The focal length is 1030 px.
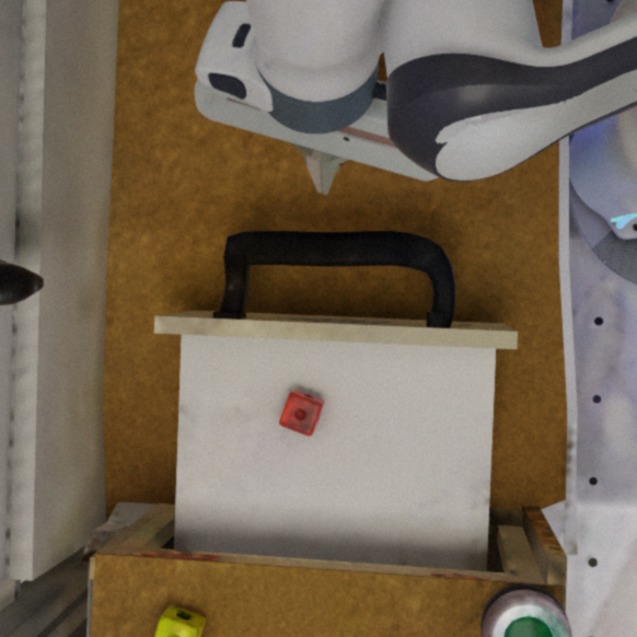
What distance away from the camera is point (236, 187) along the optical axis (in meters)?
1.109

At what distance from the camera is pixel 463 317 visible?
3.582 ft

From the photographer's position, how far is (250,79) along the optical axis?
2.349 ft

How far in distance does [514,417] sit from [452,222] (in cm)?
21.5

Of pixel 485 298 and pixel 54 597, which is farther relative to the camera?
pixel 485 298

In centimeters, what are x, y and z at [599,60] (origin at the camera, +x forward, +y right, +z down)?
(58.1, 15.8, -14.5)

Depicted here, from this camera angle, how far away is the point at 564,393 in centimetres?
108.5

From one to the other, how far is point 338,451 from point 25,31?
0.474 metres

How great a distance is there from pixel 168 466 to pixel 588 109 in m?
0.677

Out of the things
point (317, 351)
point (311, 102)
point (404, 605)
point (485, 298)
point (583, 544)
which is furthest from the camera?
point (583, 544)

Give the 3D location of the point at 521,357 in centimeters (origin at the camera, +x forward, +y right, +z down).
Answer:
(108.8, 21.3, 4.1)

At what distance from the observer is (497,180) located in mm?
1083

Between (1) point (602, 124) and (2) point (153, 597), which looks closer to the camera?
(2) point (153, 597)

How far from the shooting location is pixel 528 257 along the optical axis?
1.083 m

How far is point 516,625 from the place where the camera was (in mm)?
829

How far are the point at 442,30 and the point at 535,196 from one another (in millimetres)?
504

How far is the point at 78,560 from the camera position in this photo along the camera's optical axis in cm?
101.3

